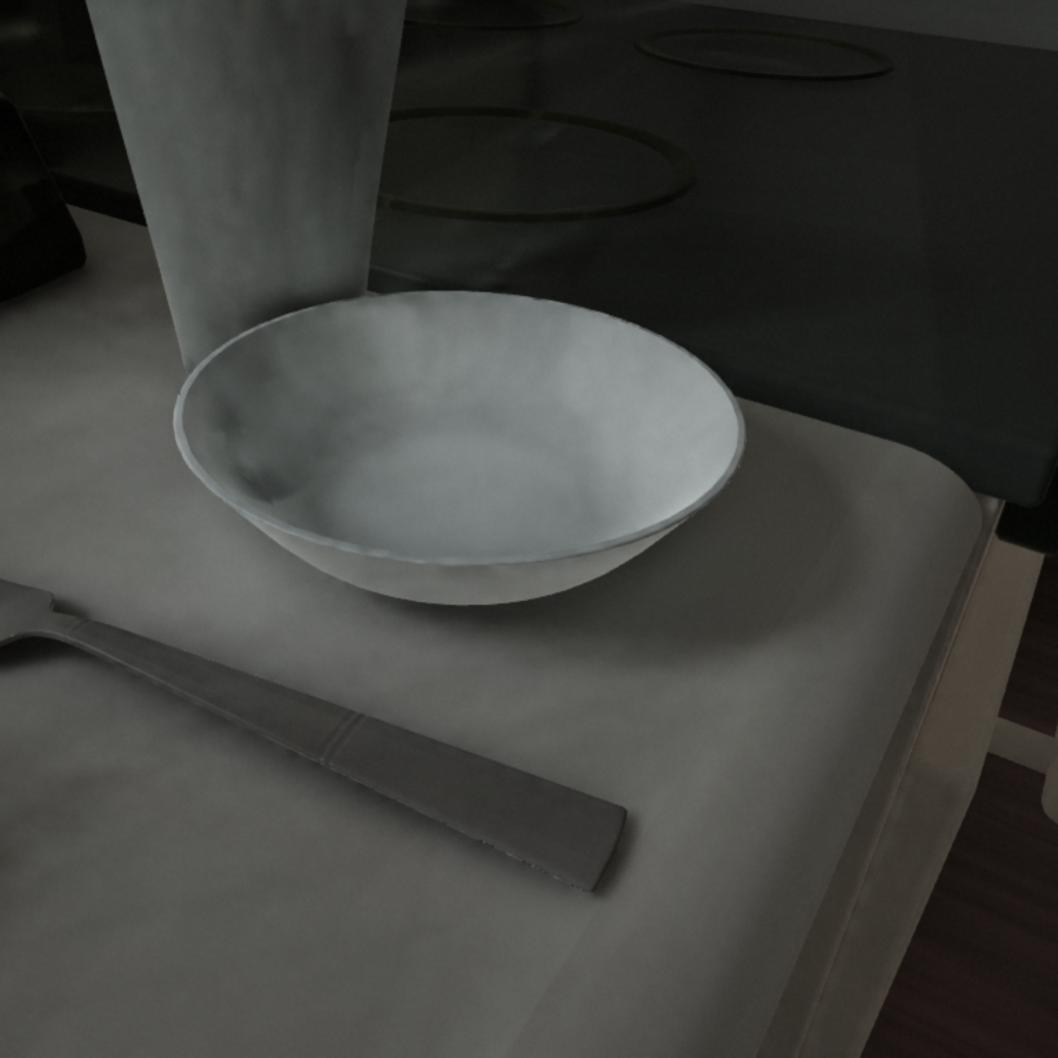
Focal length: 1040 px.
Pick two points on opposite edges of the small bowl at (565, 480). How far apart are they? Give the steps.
True size ≈ 12.9 cm
Edge pixels: (178, 447), (745, 447)
Size in pixels = 745 - 178 = 567 px
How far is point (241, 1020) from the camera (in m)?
0.16
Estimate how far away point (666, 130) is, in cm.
58.6
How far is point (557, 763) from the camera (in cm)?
20.1
